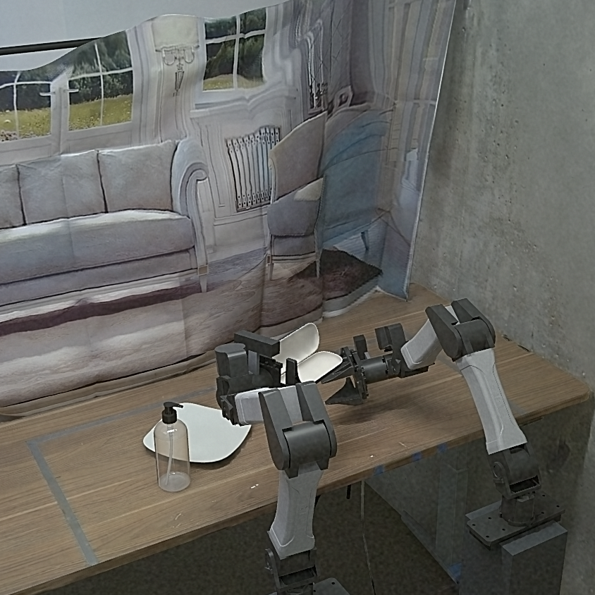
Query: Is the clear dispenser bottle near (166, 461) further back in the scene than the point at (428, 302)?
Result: no
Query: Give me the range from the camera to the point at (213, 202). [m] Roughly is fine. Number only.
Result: 2.3
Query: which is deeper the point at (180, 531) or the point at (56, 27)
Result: point at (56, 27)
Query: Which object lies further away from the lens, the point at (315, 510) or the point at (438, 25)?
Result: point at (315, 510)
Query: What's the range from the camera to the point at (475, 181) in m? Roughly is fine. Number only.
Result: 2.6
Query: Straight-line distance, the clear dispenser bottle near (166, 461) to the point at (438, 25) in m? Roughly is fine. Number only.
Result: 1.3
